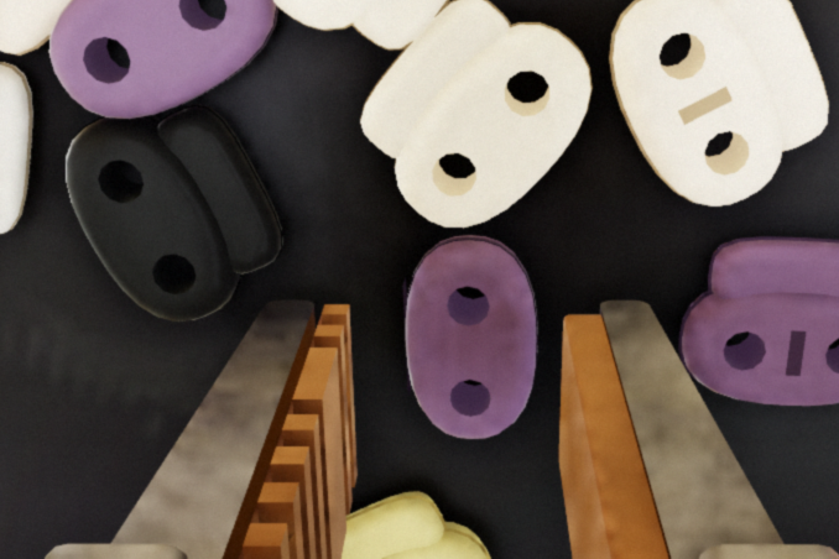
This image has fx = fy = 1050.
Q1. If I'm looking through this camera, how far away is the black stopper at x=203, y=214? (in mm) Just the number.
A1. 91

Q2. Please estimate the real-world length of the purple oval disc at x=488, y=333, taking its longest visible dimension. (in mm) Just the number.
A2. 20

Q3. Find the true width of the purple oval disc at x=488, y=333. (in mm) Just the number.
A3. 12

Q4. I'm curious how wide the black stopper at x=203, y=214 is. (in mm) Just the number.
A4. 16

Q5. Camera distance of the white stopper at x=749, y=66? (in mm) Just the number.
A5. 86

